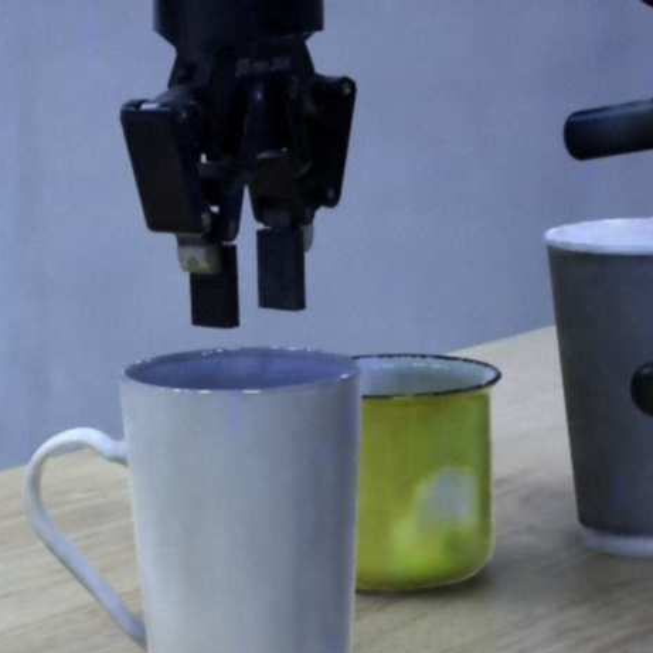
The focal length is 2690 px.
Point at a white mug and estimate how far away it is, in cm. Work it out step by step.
Pixel: (288, 445)
Edges: (41, 540), (356, 550)
Span in the image = sqrt((356 - 41)^2 + (550 - 540)^2) = 315 px
True span: about 11.2 cm
Distance from the camera = focal length * true span / span in the image = 2690 * 11.2 / 315 = 95.6 cm
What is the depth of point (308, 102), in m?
1.20
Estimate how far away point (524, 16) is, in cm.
281.7
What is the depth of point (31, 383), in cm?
235.5
